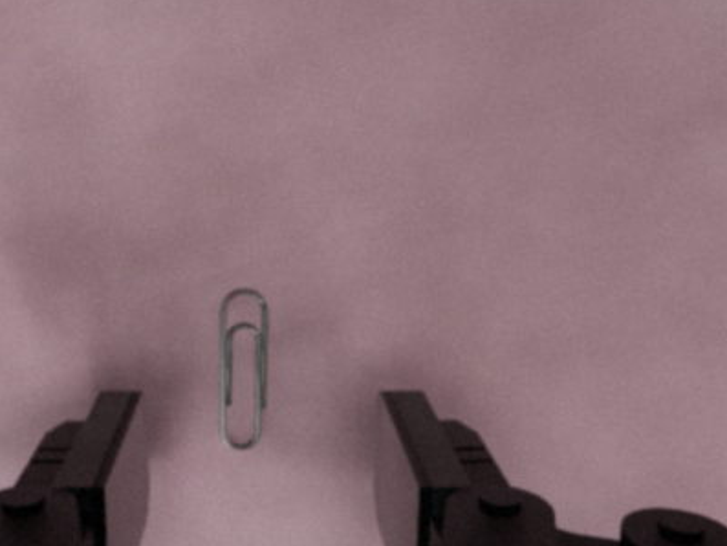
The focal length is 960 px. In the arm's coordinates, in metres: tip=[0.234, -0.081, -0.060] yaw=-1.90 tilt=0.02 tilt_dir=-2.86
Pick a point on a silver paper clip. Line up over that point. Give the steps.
Silver paper clip: pixel (260, 345)
Going straight down, the gripper lands at: (260, 429)
Gap right in the picture ≈ -0.001 m
Gap up in the picture ≈ 0.015 m
Picture right, in the arm's axes = (cos(yaw), sin(yaw)) = (cos(-1.90), sin(-1.90)) = (-0.323, -0.946)
Picture up, in the arm's axes = (-sin(yaw), cos(yaw)) = (0.946, -0.323)
Move = gap right × picture right + gap up × picture up = -0.001 × (-0.323, -0.946) + 0.015 × (0.946, -0.323) = (0.015, -0.004) m
Target = tip + move = (0.234, -0.081) + (0.015, -0.004) = (0.249, -0.085) m
Length of the move = √(0.015² + (-0.004)²) = 0.016 m
Lined up before moving (within 0.02 m)? 0.016 < 0.02, so yes
